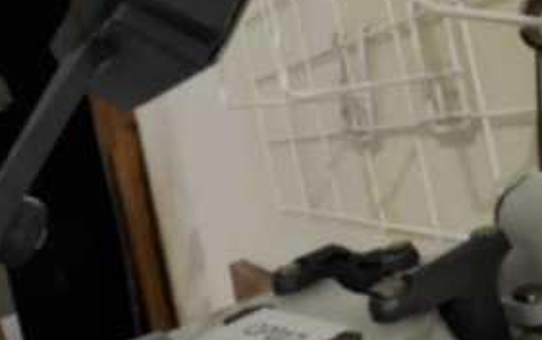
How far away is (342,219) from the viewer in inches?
17.83

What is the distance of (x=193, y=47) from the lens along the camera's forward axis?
11.8cm

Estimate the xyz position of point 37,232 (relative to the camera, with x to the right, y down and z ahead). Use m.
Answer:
(-0.201, 0.052, 0.553)

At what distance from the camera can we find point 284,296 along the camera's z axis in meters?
0.166

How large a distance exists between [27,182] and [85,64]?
2.5 centimetres

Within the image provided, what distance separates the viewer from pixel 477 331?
13.0 centimetres

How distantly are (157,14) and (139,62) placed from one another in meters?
0.016

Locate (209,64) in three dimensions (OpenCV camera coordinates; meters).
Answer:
(-0.012, -0.022, 0.125)

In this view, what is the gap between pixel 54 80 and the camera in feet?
0.408

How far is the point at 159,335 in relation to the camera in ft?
0.430

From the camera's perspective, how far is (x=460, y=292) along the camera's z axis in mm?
128

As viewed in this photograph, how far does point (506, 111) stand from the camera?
27.5 centimetres

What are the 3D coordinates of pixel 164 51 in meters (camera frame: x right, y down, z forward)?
(-0.020, -0.023, 0.117)

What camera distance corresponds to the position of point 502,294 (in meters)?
0.142
